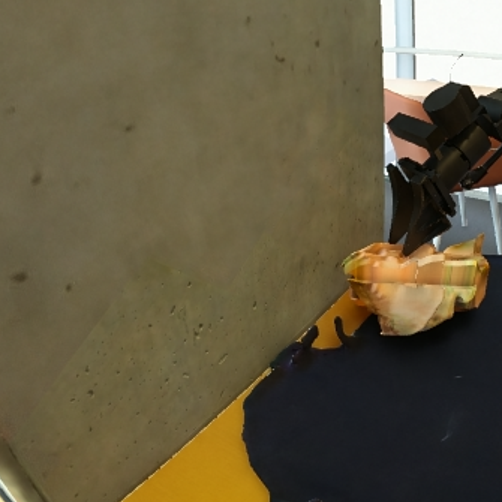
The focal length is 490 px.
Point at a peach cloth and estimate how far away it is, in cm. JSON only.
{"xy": [412, 292], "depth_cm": 61.6}
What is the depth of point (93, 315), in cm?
39.3
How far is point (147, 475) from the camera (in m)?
0.471
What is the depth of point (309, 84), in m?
0.618
